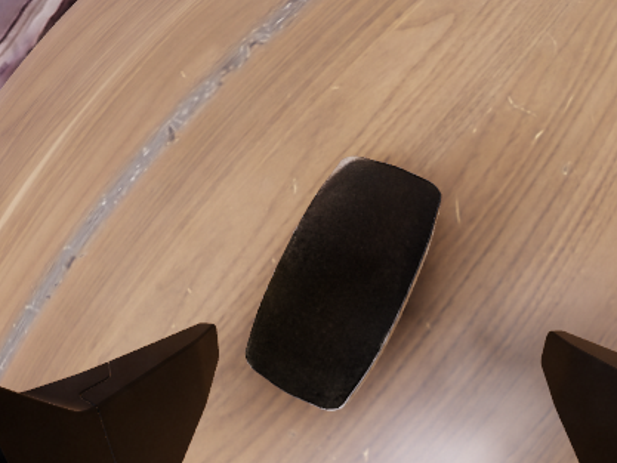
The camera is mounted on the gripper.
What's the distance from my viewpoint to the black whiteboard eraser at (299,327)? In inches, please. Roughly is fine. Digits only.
7
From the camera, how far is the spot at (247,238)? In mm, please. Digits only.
240
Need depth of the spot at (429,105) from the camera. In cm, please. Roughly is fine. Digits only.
23
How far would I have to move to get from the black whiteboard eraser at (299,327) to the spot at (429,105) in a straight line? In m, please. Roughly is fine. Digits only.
0.14
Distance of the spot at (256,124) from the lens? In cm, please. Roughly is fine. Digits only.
26
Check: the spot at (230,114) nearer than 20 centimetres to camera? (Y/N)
N
